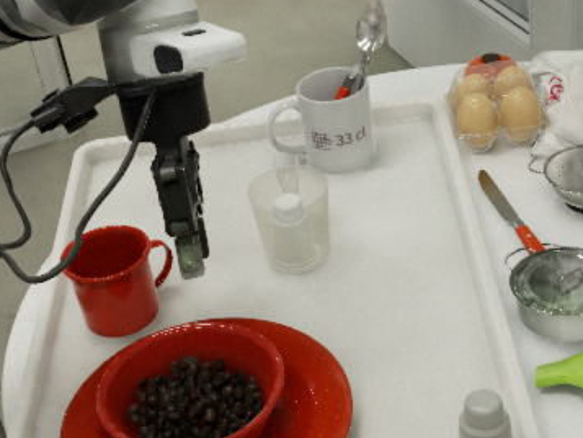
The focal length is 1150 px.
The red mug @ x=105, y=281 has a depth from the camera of 107.8 cm.
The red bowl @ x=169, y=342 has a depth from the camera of 103.8 cm.
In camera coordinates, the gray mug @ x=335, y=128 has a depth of 128.2 cm.
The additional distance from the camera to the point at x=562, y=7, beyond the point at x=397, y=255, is 105.0 cm.
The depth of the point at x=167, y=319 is 114.3 cm.
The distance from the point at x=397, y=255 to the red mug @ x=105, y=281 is 30.1 cm.
